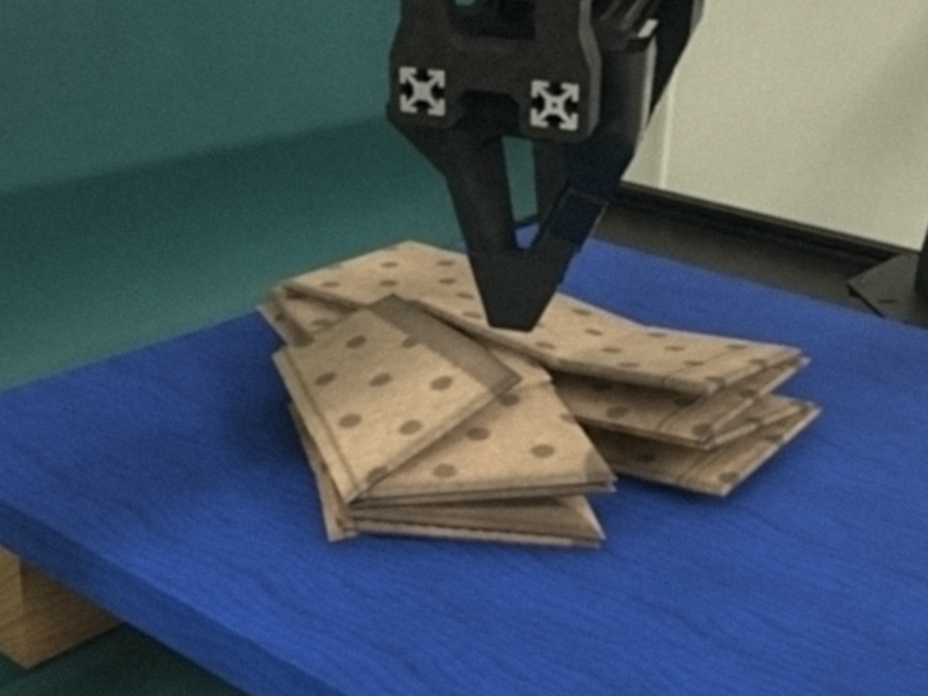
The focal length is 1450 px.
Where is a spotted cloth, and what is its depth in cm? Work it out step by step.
Position in the image: (672, 407)
Opposite edges: (289, 389), (815, 404)
Span in the image = √((815 - 289)² + (404 - 389)²) = 526 px
Actual span ≈ 20.7 cm
Distance = focal length · actual span / span in the image = 1450 · 20.7 / 526 = 57.1 cm
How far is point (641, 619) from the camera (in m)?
0.462
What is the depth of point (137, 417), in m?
0.587
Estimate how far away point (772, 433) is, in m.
0.563
